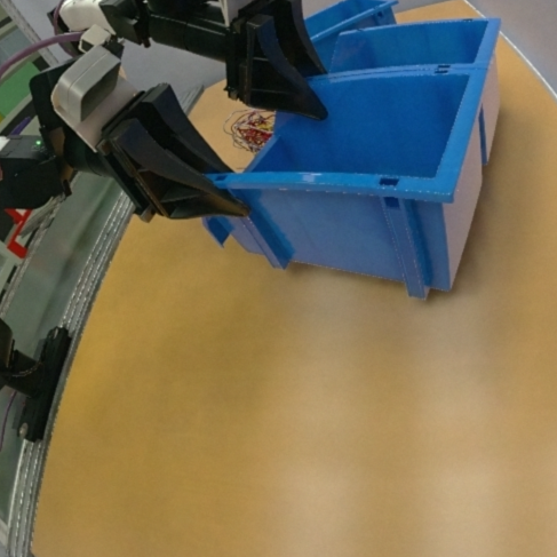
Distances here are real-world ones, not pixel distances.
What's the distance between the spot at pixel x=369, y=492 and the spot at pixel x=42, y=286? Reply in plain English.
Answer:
The spot at pixel x=369, y=492 and the spot at pixel x=42, y=286 sit about 85.4 cm from each other.
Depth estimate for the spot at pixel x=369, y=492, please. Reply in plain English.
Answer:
The spot at pixel x=369, y=492 appears at a camera distance of 22.2 cm.
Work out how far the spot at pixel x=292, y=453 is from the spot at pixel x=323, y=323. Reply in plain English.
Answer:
The spot at pixel x=323, y=323 lies at a distance from the spot at pixel x=292, y=453 of about 11.6 cm.
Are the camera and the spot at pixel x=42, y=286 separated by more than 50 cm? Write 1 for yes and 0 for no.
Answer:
1
